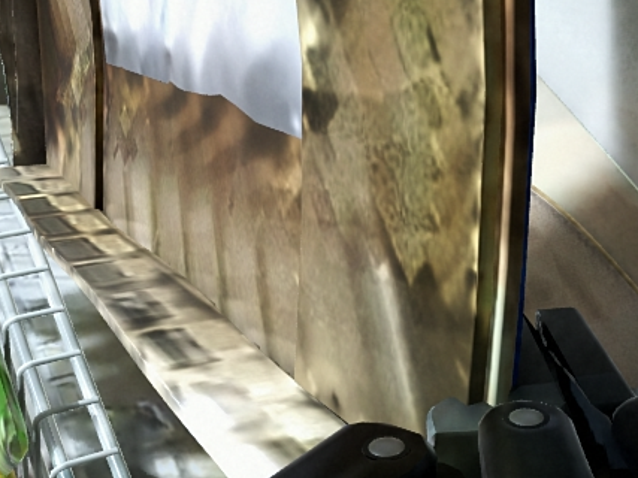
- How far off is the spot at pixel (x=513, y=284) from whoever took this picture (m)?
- It's 0.136 metres away.
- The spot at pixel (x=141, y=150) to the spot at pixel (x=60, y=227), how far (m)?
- I get 0.039 metres.
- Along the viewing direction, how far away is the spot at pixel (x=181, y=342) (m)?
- It's 0.210 metres away.
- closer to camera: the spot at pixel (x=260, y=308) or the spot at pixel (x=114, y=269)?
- The spot at pixel (x=260, y=308) is closer.
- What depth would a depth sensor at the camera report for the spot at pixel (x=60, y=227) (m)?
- Around 0.300 metres.
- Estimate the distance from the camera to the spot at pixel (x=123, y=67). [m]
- Its depth is about 0.294 metres.
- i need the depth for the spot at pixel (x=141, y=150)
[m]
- Around 0.283 metres.
